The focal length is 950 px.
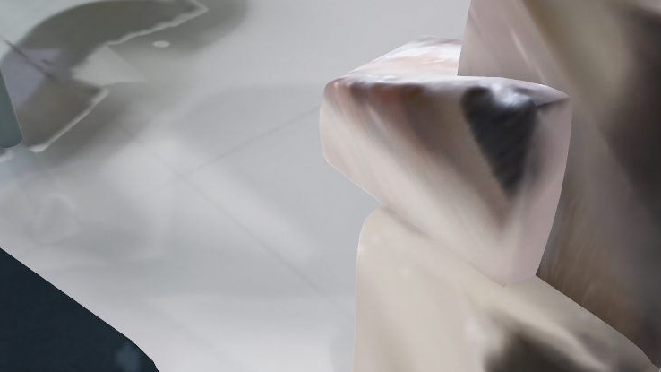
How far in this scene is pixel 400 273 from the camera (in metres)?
0.612

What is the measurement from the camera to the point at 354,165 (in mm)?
632

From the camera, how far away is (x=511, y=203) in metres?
0.522

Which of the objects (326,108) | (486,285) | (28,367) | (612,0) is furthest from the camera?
(326,108)

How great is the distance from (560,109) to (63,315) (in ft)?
0.948

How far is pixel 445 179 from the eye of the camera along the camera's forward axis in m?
0.559

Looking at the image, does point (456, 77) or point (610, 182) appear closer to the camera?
point (610, 182)

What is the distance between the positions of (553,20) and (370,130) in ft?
0.510

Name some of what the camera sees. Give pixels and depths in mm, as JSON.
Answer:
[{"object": "wrapped pack", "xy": [424, 132], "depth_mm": 558}]

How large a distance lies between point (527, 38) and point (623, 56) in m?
0.058

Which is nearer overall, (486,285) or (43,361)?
(43,361)

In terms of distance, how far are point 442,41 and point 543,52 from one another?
5.82 inches

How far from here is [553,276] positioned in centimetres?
56.1

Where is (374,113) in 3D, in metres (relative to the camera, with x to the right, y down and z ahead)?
(0.028, -0.045, 0.589)

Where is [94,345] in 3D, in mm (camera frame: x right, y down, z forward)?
(-125, 84, 501)

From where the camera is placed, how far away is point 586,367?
20.62 inches

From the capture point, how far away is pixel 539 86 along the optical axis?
0.503 meters

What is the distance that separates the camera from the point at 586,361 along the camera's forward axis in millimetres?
526
